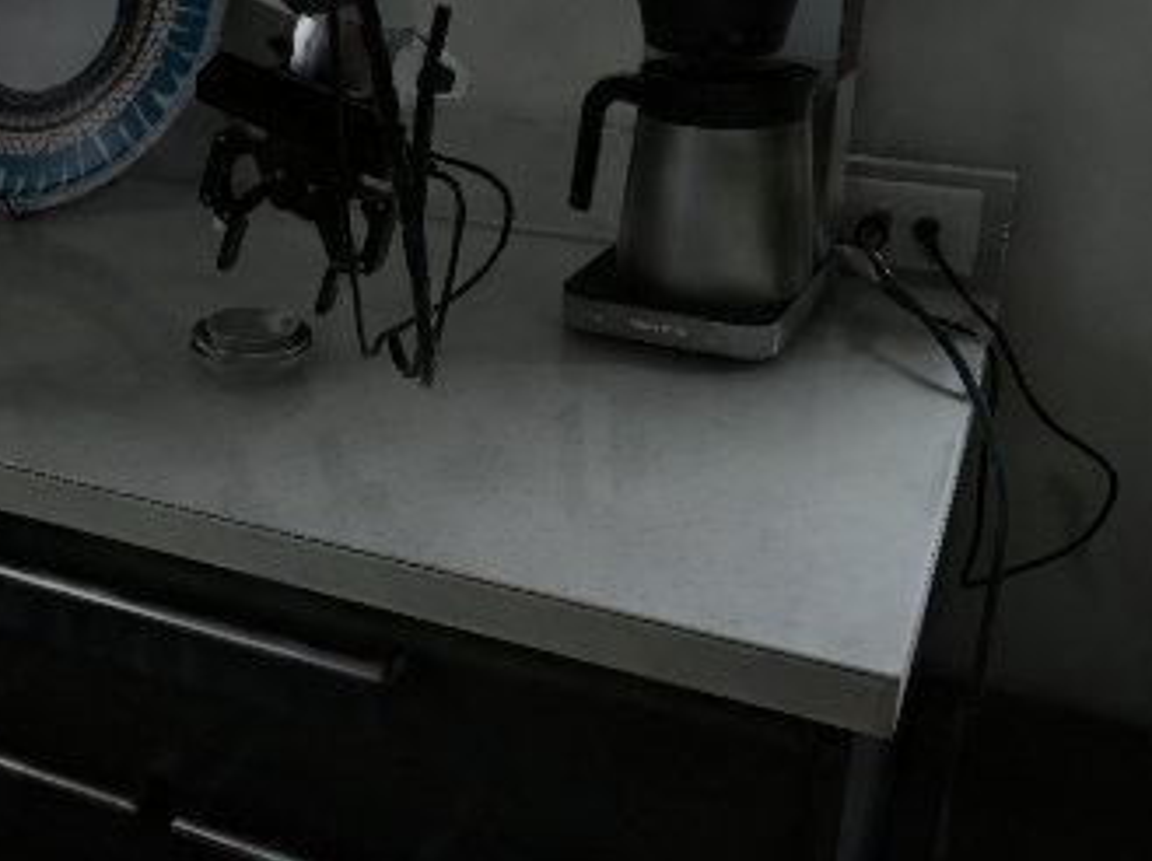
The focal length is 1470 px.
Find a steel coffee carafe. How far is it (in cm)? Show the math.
Pixel: (730, 250)
Endpoints: (574, 174), (811, 186)
Span in pixels = sqrt((811 - 574)**2 + (186 - 174)**2) = 237 px
True span ~ 18.2 cm
Depth = focal length * true span / span in pixels = 1470 * 18.2 / 237 = 112.9 cm
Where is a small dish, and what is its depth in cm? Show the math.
Pixel: (236, 337)
Endpoints: (207, 330), (297, 330)
Span in pixels = 297 - 207 = 90 px
True span ~ 6.7 cm
Depth = focal length * true span / span in pixels = 1470 * 6.7 / 90 = 109.4 cm
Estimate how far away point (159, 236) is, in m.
1.41
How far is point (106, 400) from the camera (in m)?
1.04
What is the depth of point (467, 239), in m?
1.41
